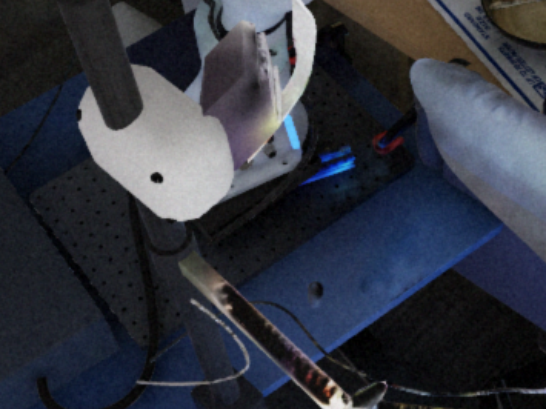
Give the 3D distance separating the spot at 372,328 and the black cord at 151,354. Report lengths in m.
0.90
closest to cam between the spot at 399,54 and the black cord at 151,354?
black cord at 151,354
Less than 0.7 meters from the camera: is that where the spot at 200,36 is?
no
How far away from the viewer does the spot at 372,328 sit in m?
2.11
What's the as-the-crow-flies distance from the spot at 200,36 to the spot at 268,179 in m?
0.23
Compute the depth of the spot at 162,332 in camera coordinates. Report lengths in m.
1.32
